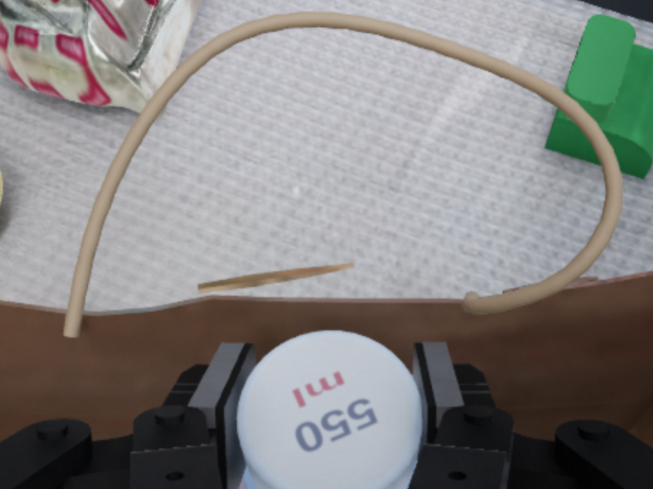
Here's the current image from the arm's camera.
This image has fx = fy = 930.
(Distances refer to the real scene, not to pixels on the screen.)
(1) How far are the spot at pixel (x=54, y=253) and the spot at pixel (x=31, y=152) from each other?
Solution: 67 mm
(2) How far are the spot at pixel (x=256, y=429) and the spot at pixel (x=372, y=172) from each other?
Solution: 370 mm
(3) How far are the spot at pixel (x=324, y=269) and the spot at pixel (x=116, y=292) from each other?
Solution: 323 mm
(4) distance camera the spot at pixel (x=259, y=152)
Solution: 541 mm
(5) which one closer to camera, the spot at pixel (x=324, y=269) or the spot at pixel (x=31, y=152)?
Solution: The spot at pixel (x=324, y=269)
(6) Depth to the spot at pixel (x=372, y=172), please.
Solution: 534 mm
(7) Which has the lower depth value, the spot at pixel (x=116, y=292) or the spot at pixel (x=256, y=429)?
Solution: The spot at pixel (x=256, y=429)
